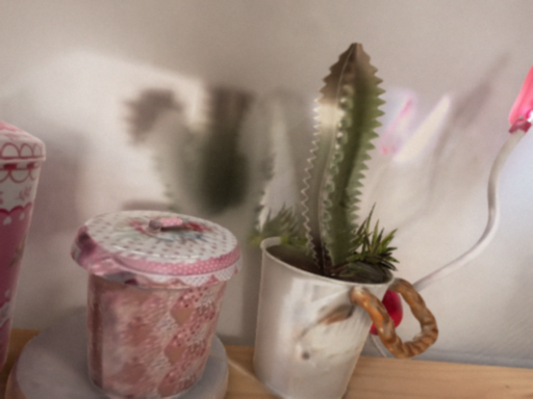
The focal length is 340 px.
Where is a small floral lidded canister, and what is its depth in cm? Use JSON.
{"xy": [125, 237], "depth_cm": 21.9}
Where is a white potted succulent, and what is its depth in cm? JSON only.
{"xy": [306, 347], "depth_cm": 26.9}
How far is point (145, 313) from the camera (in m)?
0.21
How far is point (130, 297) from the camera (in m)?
0.21
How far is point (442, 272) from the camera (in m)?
0.29
